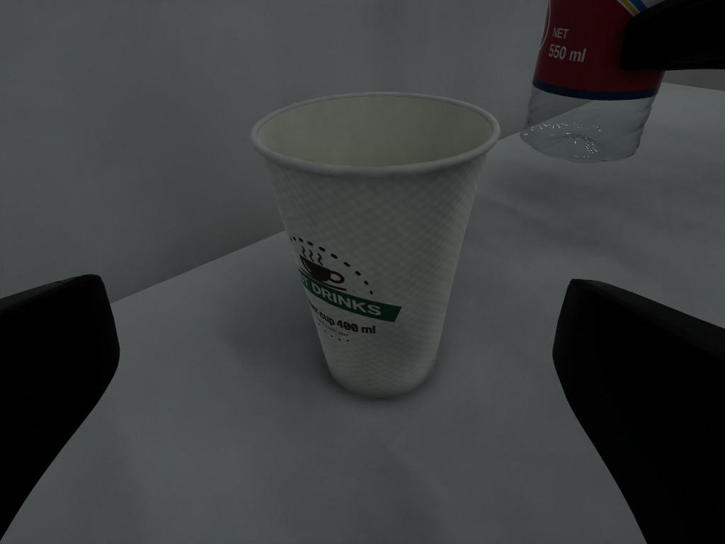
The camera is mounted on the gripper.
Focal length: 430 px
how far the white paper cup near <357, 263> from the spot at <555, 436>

11.7 cm

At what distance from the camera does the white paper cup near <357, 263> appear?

14.7 cm

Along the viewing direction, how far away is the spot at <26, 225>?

23.6 cm

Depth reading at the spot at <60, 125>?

22.6 cm

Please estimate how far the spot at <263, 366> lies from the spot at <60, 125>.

16.5 cm

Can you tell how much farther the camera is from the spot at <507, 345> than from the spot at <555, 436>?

4.3 cm

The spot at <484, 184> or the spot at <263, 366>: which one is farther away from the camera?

the spot at <484, 184>

